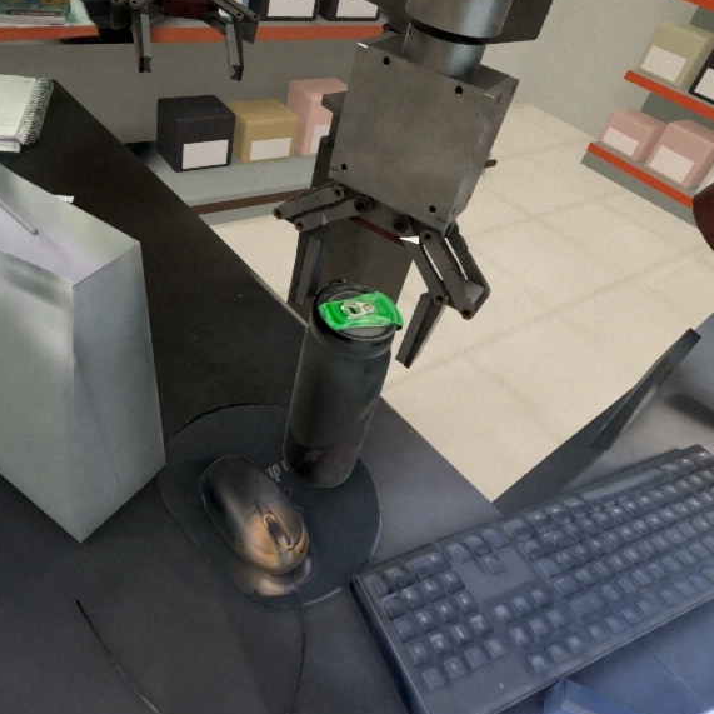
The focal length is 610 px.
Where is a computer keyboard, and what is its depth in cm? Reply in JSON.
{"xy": [673, 553], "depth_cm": 53.5}
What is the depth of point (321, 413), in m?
0.48
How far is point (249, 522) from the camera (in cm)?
48.2
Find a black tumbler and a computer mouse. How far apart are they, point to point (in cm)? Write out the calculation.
Black tumbler: pixel (309, 455), depth ≈ 52.0 cm
Computer mouse: pixel (250, 515), depth ≈ 48.5 cm
Gap in the image plane ≈ 6.3 cm
Depth gap = 52.0 - 48.5 = 3.5 cm
Total distance = √(gap in the image plane² + depth gap²) = √(6.3² + 3.5²) = 7.2 cm
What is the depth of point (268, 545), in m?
0.47
